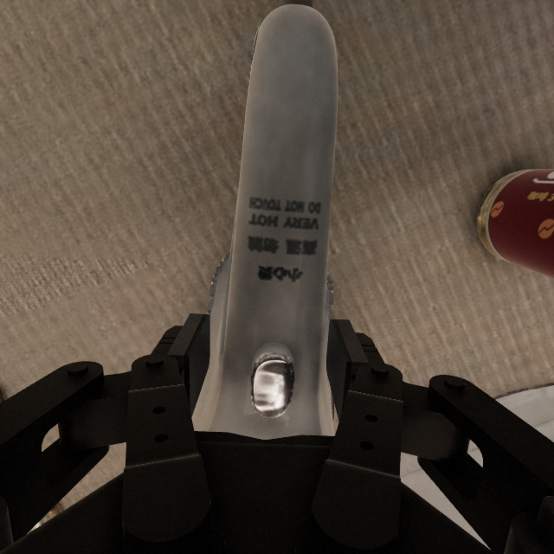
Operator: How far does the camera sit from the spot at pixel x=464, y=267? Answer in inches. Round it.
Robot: 10 inches.
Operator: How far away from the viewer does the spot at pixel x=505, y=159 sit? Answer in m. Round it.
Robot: 0.24 meters.
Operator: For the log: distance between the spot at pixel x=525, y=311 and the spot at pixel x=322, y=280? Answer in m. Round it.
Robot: 0.20 meters.
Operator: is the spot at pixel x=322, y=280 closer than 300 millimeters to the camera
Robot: Yes.
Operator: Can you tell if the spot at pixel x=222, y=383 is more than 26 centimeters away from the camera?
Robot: No.
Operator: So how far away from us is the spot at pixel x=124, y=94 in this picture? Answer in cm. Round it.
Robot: 23 centimeters.
